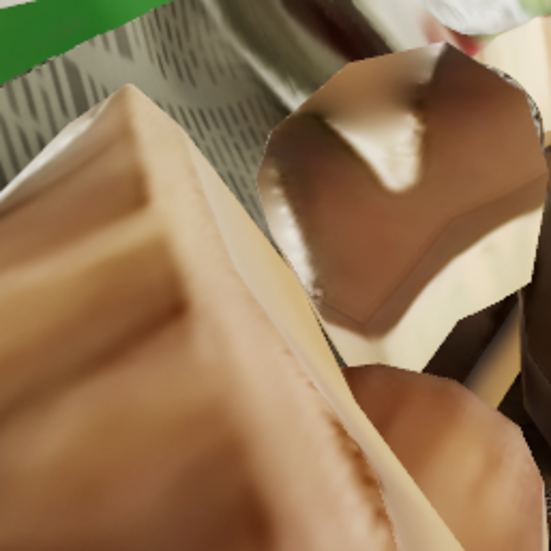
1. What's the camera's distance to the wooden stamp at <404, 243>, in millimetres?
71 mm
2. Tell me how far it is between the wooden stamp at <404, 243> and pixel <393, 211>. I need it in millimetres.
5 mm
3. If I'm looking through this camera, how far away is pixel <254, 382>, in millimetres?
43 mm
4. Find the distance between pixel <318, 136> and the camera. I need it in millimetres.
83 mm
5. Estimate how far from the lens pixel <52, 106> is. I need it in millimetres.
91 mm
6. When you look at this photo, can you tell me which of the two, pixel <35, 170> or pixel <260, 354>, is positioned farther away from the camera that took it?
pixel <35, 170>
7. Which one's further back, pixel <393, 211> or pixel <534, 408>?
pixel <534, 408>
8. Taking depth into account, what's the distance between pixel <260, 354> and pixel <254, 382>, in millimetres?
2 mm
